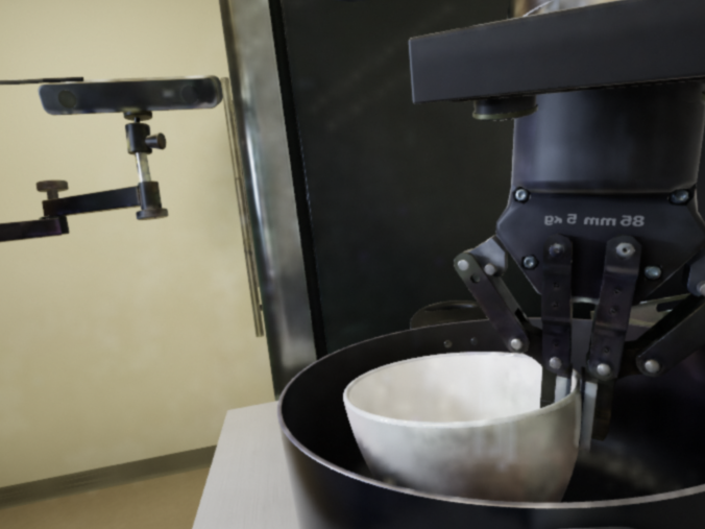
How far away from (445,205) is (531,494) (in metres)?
0.481

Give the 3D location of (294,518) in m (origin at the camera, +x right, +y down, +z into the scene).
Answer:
(-0.041, 0.179, 0.308)

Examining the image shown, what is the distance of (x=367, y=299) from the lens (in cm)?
62.6

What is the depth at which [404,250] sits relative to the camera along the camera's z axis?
24.87 inches

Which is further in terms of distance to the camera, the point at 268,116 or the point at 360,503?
the point at 268,116

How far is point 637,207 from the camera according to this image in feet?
0.633

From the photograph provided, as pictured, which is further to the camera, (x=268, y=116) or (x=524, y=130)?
(x=268, y=116)

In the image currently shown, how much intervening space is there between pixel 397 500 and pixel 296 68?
57.5cm

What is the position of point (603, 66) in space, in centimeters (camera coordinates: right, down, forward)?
(6.8, -5.4, 12.1)

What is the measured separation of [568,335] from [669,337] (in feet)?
0.125

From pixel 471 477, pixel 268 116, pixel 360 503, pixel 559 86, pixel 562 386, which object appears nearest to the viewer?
pixel 559 86

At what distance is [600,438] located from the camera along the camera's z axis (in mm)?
216

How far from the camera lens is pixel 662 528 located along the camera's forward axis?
129 millimetres

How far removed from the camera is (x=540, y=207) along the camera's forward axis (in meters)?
0.210

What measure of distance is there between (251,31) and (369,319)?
43.0cm

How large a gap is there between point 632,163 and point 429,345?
23.0 cm

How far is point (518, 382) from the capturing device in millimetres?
290

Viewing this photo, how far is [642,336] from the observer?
217 mm

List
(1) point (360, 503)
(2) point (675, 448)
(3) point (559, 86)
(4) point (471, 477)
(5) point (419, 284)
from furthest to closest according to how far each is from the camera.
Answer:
(5) point (419, 284) → (2) point (675, 448) → (4) point (471, 477) → (1) point (360, 503) → (3) point (559, 86)

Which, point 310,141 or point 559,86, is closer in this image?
point 559,86

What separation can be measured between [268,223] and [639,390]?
450 mm

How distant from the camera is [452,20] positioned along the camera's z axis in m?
0.626

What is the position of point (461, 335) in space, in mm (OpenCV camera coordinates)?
(91, 59, 370)
